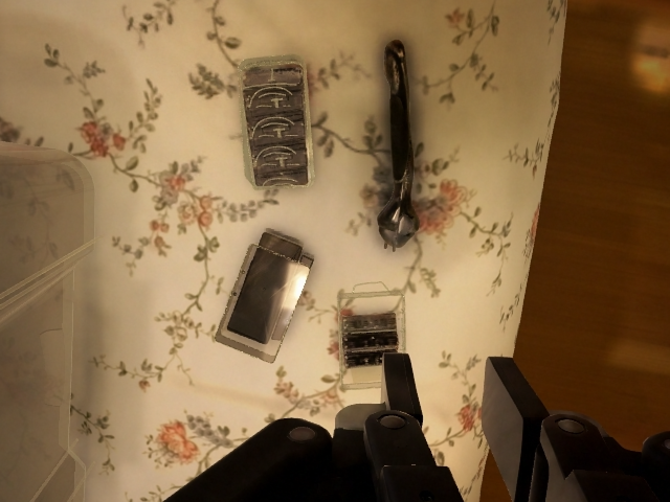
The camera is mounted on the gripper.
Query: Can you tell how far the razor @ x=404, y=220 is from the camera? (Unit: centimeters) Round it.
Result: 38 centimeters.
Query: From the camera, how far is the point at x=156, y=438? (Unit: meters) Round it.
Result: 0.44 meters.
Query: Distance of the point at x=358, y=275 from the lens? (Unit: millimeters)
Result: 404 millimeters.
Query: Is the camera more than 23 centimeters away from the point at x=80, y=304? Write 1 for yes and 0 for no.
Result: 1
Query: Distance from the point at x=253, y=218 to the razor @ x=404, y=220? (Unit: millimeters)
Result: 102 millimeters.
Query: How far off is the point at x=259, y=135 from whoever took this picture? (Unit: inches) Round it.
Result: 15 inches.
